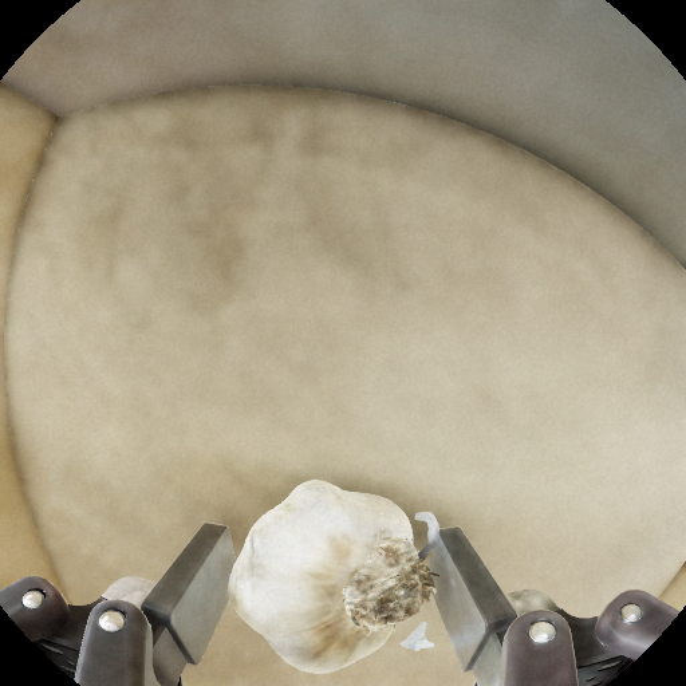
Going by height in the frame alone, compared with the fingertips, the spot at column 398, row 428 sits higher.
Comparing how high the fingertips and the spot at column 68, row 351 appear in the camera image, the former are lower.
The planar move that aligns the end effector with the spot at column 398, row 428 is 2 cm right and 4 cm up.
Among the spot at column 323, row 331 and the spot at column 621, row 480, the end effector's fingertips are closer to the spot at column 323, row 331.
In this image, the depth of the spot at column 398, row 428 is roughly 8 cm.
